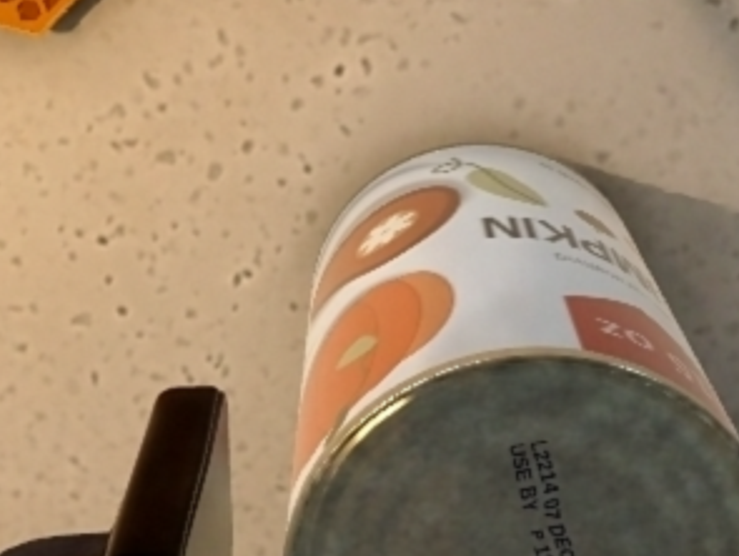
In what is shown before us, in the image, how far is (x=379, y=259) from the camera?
0.829ft

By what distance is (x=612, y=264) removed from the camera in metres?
0.24

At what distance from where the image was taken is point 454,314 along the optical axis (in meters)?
0.21

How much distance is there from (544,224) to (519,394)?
0.06 m

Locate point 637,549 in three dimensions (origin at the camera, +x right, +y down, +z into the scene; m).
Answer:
(0.040, 0.040, 0.212)

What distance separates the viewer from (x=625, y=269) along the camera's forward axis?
0.807ft

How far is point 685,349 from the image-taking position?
22.7cm

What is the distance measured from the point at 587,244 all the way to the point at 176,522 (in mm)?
136

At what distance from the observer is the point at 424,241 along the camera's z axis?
248mm

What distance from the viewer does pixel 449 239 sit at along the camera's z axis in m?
0.24

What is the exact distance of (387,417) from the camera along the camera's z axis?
0.664ft

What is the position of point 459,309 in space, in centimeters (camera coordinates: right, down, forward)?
(1.4, 0.5, 21.5)

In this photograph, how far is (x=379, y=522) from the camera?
21.0cm

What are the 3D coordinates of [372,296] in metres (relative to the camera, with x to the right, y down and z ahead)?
(0.000, 0.003, 0.239)
